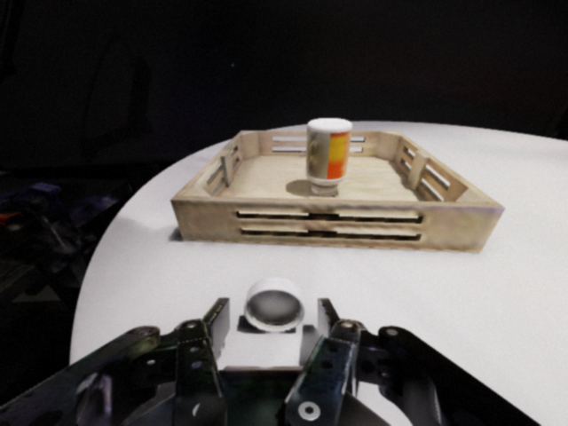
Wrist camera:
Please tell me the depth of the white lid at [273, 295] as seen from the camera.
Answer:
It's about 158 mm away.
Which sits in front relative to the camera, pixel [333, 222] or the wooden tray at [264, 195]?
Answer:
pixel [333, 222]
Figure out whether pixel [288, 415] or pixel [168, 276] is nearer the camera.
Answer:
Should be pixel [288, 415].
Which is farther from the spot the photo was taken from, pixel [188, 165] or pixel [409, 343]?
Answer:
Pixel [188, 165] is the more distant one.
Estimate the real-world distance between pixel [188, 165] and the wooden tray at [264, 195].
Answer:
~205 mm
Pick the nearer of pixel [406, 334] and pixel [270, 202].
Answer:
Pretty sure it's pixel [406, 334].
Pixel [406, 334] from pixel [270, 202], distance?
Answer:
approx 145 mm
